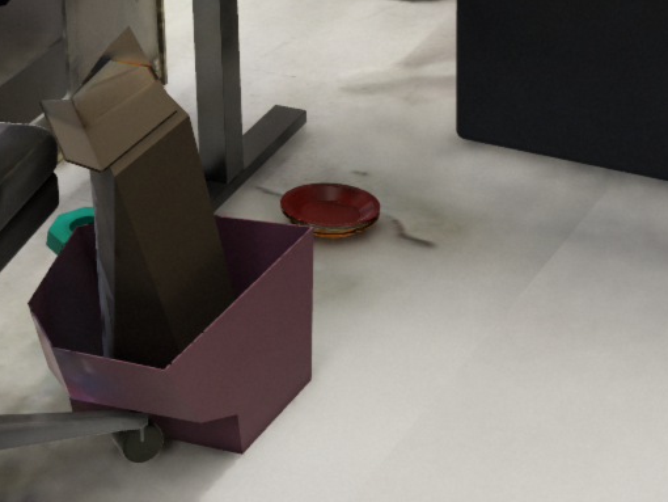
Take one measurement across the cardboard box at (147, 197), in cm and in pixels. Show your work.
Actual span ≈ 16.8 cm
Opposite edges: (94, 212), (205, 181)
Apparent span = √((205 - 94)² + (212 - 181)²) = 115 px
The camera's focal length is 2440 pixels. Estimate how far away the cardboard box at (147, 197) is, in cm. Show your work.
Distance = focal length × actual span / apparent span = 2440 × 16.8 / 115 = 356.5 cm
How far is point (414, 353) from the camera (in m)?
3.95
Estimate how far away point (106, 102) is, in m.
3.55
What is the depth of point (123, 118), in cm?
350.4
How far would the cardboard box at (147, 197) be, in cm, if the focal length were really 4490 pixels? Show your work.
Distance = focal length × actual span / apparent span = 4490 × 16.8 / 115 = 655.9 cm
